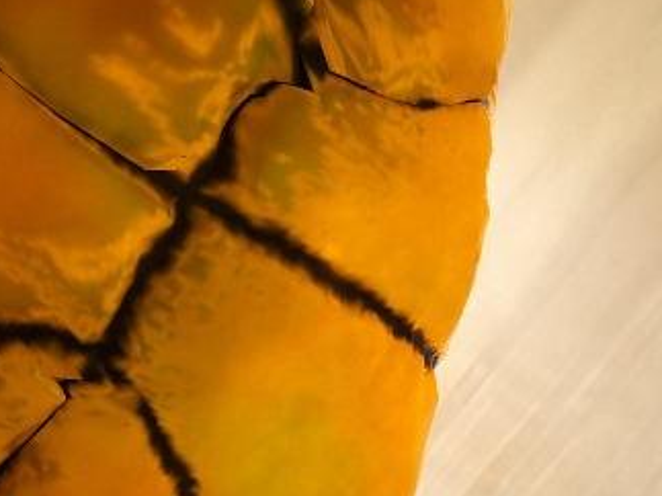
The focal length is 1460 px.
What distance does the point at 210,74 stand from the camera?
140 mm

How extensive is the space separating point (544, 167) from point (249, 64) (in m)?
0.238

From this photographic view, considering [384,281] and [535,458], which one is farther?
[535,458]

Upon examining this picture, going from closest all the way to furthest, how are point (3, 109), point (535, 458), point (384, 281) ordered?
point (3, 109) → point (384, 281) → point (535, 458)

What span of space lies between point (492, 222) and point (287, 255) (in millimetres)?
225

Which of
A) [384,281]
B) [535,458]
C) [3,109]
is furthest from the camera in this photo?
[535,458]

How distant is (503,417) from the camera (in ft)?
1.298

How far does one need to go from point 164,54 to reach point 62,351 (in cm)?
3.0

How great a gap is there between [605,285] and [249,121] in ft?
0.892

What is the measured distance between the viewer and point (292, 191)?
0.477 feet

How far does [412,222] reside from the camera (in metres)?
0.153

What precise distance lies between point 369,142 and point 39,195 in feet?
0.113

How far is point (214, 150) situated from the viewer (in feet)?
0.467

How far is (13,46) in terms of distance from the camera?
0.437ft

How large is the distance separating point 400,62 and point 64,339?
44mm

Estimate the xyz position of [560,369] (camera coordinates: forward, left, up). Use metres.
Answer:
(0.403, -0.062, -0.033)

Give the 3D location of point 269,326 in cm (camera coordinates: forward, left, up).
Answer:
(14.8, 0.6, -0.8)

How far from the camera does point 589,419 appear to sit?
0.418 meters

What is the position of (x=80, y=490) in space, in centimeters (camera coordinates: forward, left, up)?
(13.9, 2.4, -2.3)

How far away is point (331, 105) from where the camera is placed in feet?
0.479

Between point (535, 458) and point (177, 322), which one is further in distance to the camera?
point (535, 458)

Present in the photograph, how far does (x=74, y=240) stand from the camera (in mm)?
136
